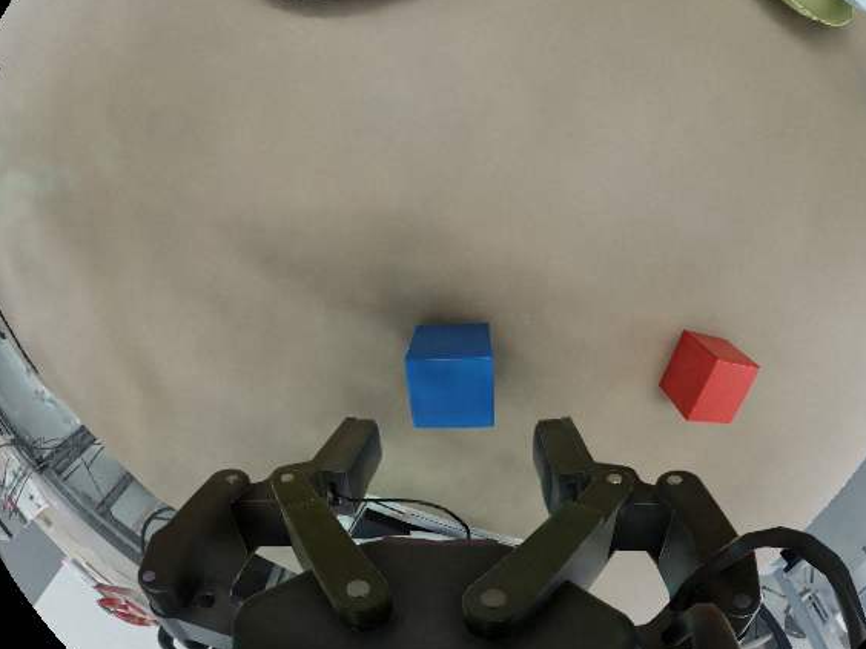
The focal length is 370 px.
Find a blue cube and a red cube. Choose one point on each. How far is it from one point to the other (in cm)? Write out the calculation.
Blue cube: pixel (439, 352), depth ≈ 20.2 cm
Red cube: pixel (713, 395), depth ≈ 20.1 cm
Difference in the image plane ≈ 18.5 cm
Depth difference = 20.2 - 20.1 = 0.1 cm
Straight-line distance = sqrt(difference in the image plane^2 + depth difference^2) = sqrt(18.5^2 + 0.1^2) = 18.5 cm
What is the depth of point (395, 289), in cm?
23.5
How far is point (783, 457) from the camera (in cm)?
29.1
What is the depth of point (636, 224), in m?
0.22
